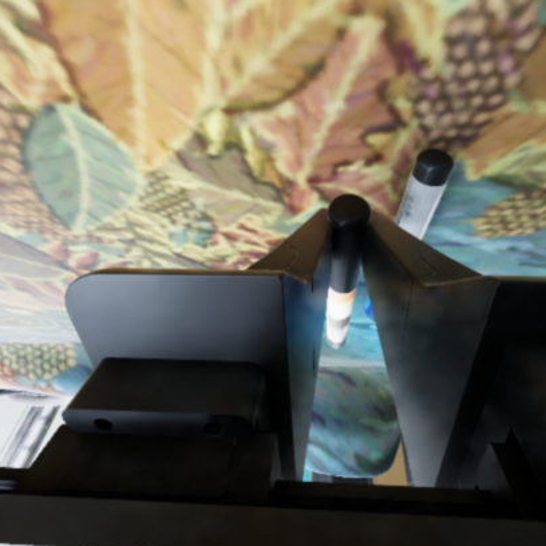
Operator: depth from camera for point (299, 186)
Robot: It's 12.5 cm away.
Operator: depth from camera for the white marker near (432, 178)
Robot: It's 9.6 cm away.
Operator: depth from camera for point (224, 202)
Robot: It's 14.2 cm away.
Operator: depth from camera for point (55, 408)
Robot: It's 63.9 cm away.
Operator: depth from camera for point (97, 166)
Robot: It's 13.1 cm away.
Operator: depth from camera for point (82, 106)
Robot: It's 10.5 cm away.
